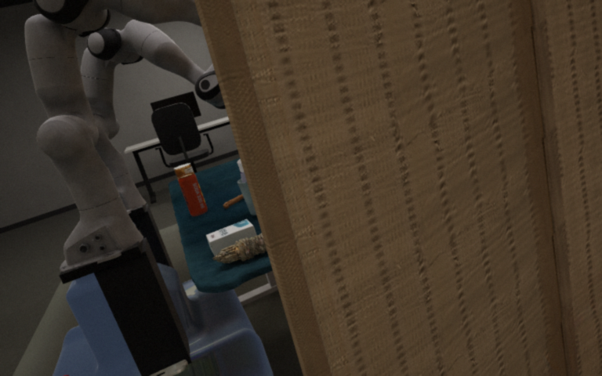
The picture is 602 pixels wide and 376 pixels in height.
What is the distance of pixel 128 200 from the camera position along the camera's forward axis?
5.114 feet

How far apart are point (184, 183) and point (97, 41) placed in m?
0.553

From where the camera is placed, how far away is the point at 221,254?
2.836 ft

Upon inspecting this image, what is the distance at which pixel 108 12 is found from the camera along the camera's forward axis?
1.066 meters

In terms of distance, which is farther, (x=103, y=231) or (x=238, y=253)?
(x=103, y=231)

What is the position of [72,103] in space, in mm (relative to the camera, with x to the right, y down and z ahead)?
(-600, -221, 1064)

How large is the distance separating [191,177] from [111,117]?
1.688ft

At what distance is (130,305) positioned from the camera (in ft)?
3.738

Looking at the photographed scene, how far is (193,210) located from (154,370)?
19.26 inches

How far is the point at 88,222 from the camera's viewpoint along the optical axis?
108.3 cm

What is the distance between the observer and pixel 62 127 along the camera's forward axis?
964mm

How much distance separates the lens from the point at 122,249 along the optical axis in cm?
110.2

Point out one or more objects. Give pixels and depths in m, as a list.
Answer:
- beige rope [251,244]: 0.863 m
- red can [198,206]: 1.314 m

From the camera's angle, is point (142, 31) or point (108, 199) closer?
point (108, 199)

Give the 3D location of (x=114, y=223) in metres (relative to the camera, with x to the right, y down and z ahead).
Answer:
(-0.506, 0.097, 1.098)

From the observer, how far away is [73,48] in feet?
3.375

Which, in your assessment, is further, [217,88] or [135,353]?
[217,88]

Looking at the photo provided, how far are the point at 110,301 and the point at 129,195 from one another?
55.1 centimetres
